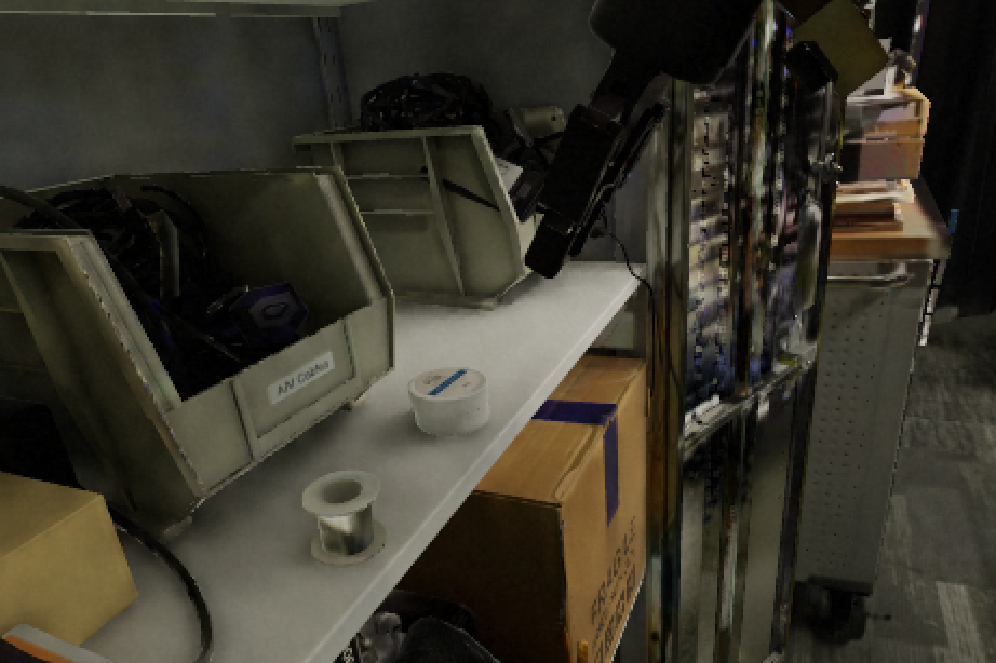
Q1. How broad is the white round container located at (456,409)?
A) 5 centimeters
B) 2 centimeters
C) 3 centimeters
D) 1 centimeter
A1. A

